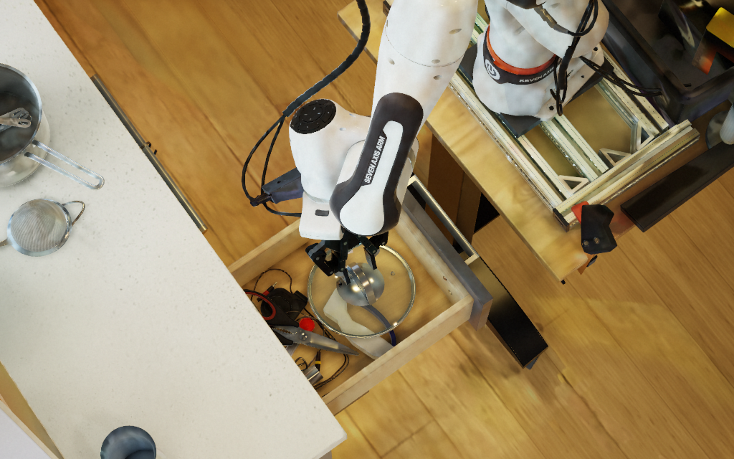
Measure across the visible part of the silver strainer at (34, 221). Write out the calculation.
Real size: about 8.9 cm
Opposite edges: (13, 213), (69, 235)
Size in pixels = sqrt((69 - 13)^2 + (235 - 213)^2) = 60 px
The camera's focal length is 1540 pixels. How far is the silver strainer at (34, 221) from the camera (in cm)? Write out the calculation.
Depth = focal length * real size / size in pixels = 1540 * 8.9 / 60 = 228.4 cm
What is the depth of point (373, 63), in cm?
343.5
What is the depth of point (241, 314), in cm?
229.3
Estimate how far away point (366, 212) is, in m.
2.09
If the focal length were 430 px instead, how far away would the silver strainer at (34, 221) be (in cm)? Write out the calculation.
Depth = focal length * real size / size in pixels = 430 * 8.9 / 60 = 63.8 cm
